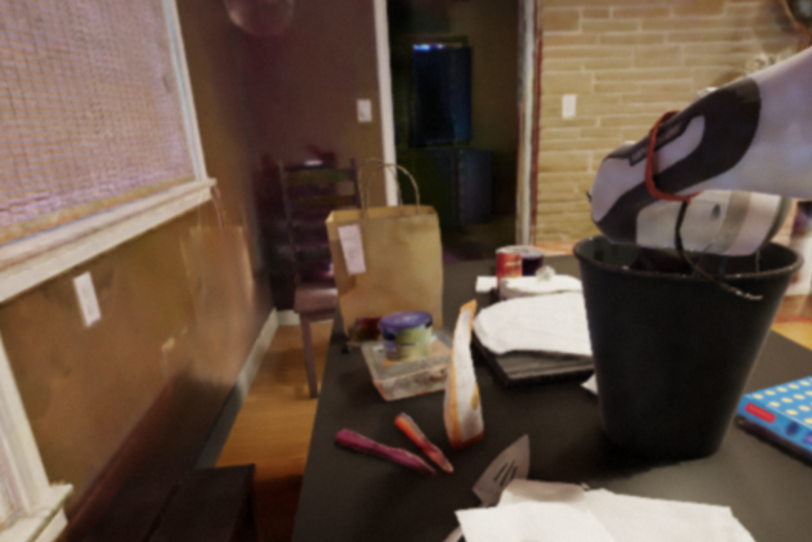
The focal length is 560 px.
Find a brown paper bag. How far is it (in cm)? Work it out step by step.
Position in the image: (378, 263)
Edges: (331, 252), (440, 238)
Apparent size = √((440 - 331)² + (252 - 238)²) = 110 px
Actual size ≈ 21.9 cm
Distance = focal length × actual size / apparent size = 560 × 21.9 / 110 = 111.5 cm
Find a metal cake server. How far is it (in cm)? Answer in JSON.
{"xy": [518, 449], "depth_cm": 74.7}
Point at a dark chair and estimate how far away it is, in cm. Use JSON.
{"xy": [312, 303], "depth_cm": 253.8}
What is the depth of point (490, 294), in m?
1.52
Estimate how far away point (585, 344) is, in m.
1.03
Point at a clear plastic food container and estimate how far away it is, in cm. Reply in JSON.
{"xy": [392, 387], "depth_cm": 93.9}
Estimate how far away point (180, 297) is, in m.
1.95
